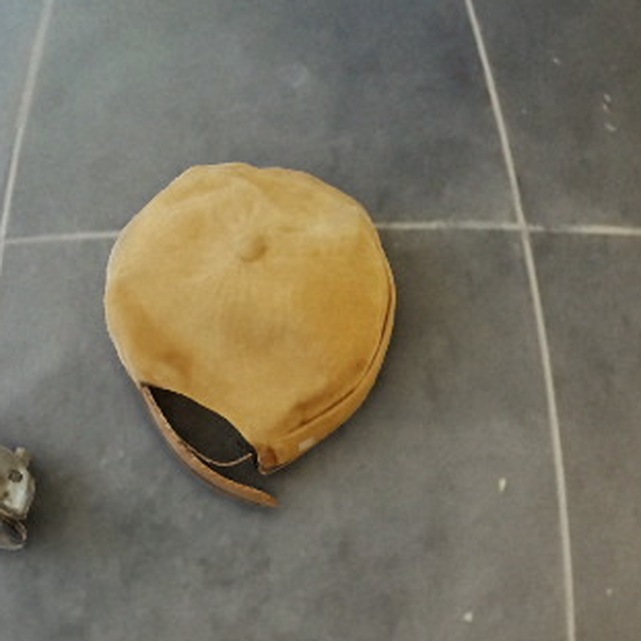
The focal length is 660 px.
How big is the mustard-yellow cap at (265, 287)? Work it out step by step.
True size ≈ 18.8 cm
Opposite edges: (153, 422), (345, 193)
Size in pixels = √((345 − 153)² + (422 − 193)²) = 299 px
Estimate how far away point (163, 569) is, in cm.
40.3
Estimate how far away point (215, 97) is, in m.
0.513
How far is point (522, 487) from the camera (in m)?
0.425
